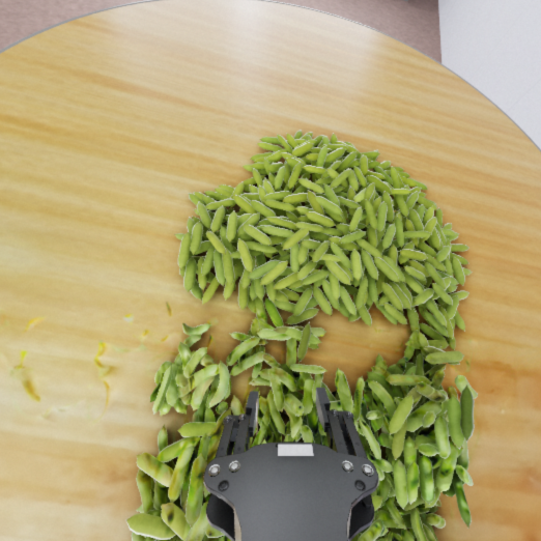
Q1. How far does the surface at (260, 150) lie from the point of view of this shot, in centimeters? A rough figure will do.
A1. Close to 40 cm.

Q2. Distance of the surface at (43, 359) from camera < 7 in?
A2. No.

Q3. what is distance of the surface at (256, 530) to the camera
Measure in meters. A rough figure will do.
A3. 0.08 m, roughly.

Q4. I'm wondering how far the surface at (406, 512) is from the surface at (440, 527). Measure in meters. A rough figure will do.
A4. Around 0.04 m.

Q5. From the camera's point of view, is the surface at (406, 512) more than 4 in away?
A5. Yes.

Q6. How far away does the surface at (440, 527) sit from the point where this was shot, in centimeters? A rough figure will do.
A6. 20 cm from the camera.

